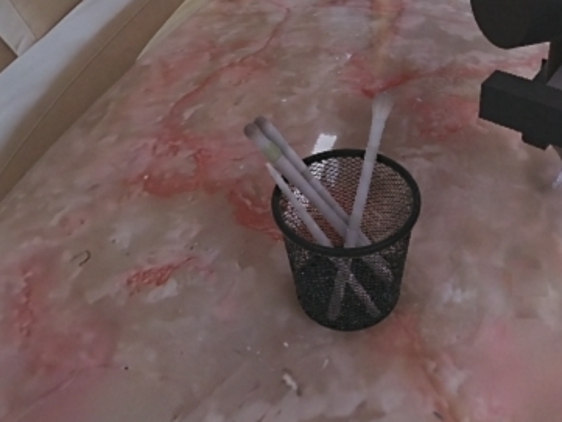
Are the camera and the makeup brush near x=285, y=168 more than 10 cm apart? yes
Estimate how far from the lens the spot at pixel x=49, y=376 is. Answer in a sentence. I'd say 30.9 cm.
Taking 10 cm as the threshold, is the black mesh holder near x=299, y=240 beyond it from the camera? yes
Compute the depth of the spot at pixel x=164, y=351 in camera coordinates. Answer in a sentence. It's 31.6 cm away.
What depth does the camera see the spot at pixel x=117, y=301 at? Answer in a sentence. It's roughly 35.2 cm from the lens.
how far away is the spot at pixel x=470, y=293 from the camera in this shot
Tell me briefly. Roughly 31.6 cm from the viewpoint.
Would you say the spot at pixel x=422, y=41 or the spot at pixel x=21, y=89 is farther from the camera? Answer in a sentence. It would be the spot at pixel x=422, y=41.
